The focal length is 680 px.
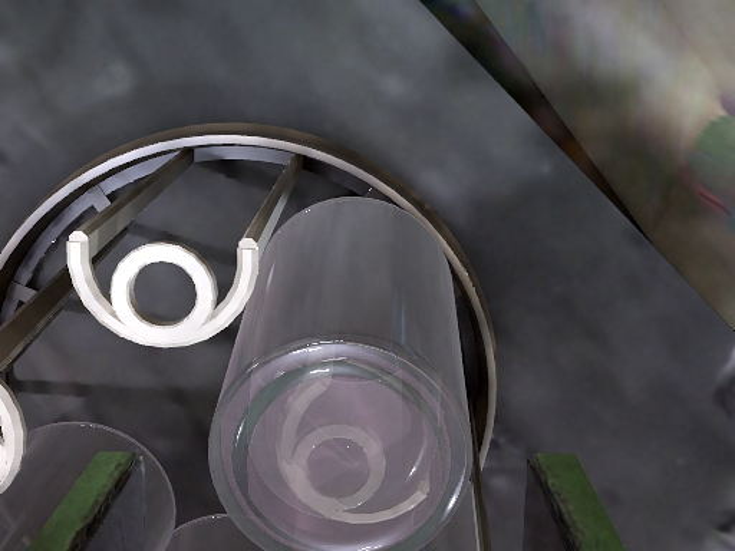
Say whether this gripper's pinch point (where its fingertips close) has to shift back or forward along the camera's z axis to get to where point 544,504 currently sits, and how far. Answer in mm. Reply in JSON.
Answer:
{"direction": "back", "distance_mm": 23}

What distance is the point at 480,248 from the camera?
283 mm

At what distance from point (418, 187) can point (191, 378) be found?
12.4 centimetres

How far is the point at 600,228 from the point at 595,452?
0.332 feet

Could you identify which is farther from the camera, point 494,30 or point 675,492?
point 494,30

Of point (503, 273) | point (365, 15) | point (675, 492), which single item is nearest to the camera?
point (365, 15)

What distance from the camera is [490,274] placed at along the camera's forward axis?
286mm

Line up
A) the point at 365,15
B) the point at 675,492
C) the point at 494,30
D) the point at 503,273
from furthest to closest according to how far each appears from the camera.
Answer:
the point at 494,30 > the point at 675,492 > the point at 503,273 > the point at 365,15

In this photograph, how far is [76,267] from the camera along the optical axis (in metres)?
0.135

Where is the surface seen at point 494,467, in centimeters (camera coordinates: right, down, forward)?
(5.7, 8.6, 30.3)

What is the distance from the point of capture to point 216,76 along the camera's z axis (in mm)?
264

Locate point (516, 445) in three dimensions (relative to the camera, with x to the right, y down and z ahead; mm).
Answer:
(66, 76, 301)

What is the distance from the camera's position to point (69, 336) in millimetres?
280

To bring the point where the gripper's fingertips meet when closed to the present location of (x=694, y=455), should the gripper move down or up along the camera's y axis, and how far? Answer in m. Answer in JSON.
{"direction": "down", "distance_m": 0.041}

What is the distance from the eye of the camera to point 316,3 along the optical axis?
261 mm

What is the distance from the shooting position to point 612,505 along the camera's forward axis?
1.017 ft

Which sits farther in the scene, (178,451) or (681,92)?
(681,92)

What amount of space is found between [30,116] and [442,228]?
16.7 cm

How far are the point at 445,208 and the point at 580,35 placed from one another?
304mm

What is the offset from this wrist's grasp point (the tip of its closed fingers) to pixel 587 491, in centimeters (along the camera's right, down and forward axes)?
(4.1, -0.6, -2.2)

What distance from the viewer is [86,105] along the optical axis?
0.863 feet

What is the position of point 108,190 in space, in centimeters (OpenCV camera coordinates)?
(-10.1, -3.3, 26.4)

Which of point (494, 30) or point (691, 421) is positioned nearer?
point (691, 421)

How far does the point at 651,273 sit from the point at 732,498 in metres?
0.117

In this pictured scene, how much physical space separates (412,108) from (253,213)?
0.077 m

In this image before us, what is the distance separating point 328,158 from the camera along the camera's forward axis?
0.827 ft

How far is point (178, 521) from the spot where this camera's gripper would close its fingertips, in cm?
19.7
